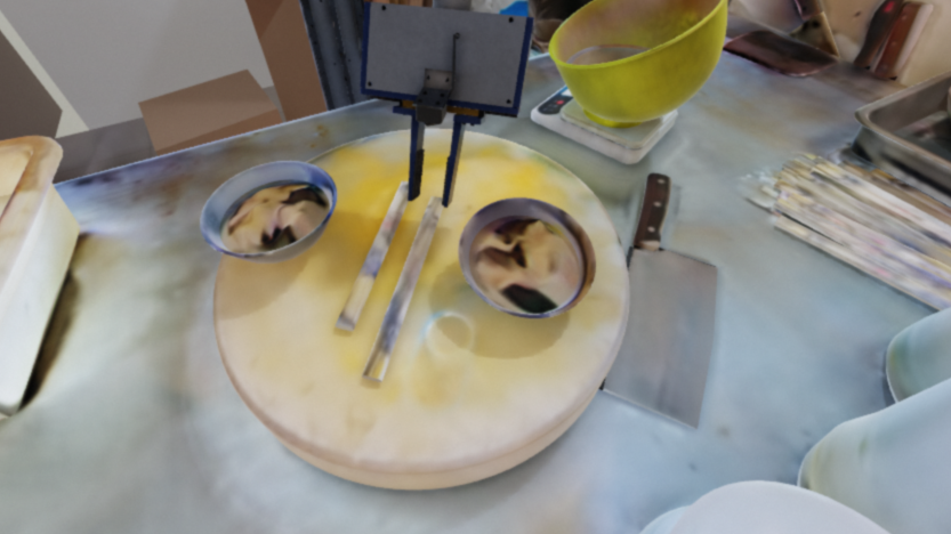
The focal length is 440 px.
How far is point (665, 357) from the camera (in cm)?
42.0
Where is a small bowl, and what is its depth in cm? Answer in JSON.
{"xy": [252, 228], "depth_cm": 42.6}
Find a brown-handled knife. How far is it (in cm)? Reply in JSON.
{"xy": [910, 32], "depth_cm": 70.6}
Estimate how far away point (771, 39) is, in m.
0.85
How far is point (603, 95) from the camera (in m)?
0.54
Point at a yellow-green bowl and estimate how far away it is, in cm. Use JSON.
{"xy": [677, 56], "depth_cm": 48.2}
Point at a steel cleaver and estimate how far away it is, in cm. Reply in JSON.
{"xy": [675, 326], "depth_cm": 44.3}
